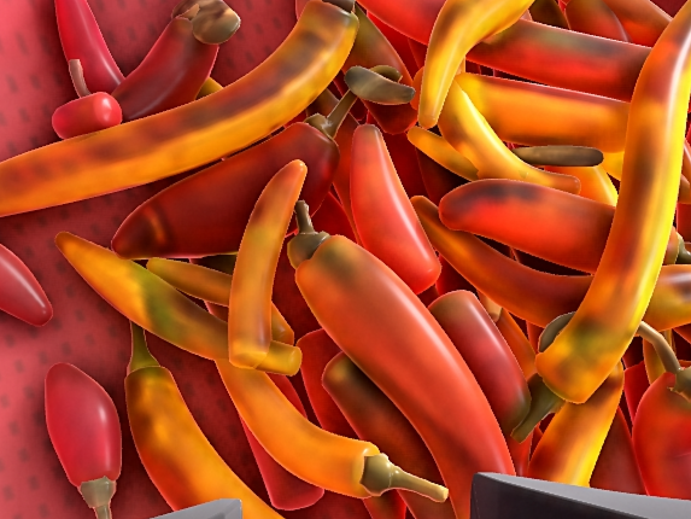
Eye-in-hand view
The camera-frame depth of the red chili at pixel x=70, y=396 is 19.9cm.
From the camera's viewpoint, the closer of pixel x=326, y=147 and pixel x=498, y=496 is pixel x=498, y=496.
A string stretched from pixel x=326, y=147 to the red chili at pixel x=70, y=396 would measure 7.9cm.
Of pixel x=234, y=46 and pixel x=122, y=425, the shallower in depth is pixel x=122, y=425.
